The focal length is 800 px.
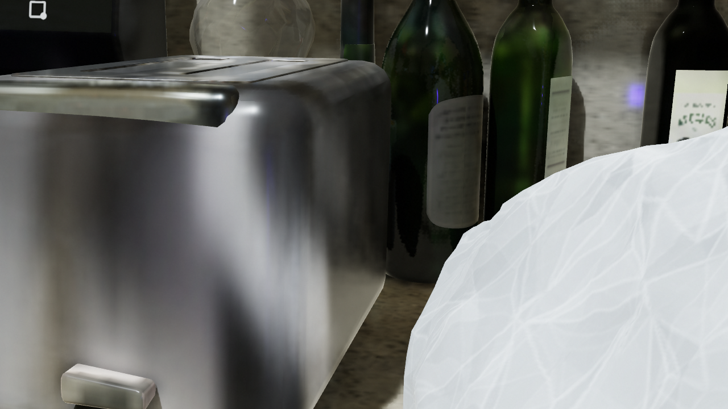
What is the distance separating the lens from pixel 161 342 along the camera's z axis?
0.365 metres

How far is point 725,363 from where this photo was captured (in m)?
0.201

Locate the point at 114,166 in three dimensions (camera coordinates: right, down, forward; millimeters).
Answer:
(-111, -17, 358)

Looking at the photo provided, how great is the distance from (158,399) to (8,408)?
7.9cm

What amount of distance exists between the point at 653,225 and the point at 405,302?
369 millimetres

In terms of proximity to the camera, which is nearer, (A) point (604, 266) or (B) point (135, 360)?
(A) point (604, 266)

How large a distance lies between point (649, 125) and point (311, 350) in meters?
0.404

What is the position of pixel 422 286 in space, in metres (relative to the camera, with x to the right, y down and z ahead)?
(0.047, 0.065, 0.640)

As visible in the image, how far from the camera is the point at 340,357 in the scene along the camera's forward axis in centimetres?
45.2

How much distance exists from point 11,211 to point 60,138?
4.3 cm

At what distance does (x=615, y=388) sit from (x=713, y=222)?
0.056 metres

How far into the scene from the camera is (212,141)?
0.347 metres

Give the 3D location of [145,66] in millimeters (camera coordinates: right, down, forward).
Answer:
(-130, -82, 476)

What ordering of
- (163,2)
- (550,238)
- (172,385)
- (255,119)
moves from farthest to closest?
(163,2) → (172,385) → (255,119) → (550,238)

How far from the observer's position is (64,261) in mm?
369

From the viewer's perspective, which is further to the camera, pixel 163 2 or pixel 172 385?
pixel 163 2

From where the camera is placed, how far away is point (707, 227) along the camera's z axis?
23.2 cm

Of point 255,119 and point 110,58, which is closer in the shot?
point 255,119

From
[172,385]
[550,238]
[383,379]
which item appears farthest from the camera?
[383,379]

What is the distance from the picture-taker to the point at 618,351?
0.782 ft

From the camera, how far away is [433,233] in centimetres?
63.2

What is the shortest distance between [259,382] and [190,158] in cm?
10.4

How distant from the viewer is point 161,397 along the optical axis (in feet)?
1.209
